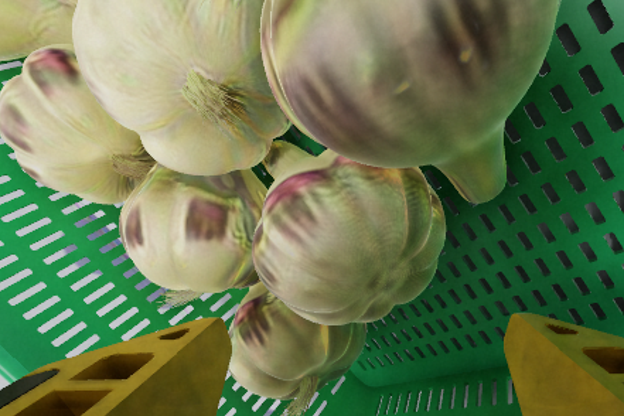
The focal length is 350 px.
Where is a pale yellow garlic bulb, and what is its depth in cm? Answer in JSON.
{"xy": [392, 241], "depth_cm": 9.0}
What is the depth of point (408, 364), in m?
0.185
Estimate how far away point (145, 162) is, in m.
0.140
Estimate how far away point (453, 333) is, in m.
0.159
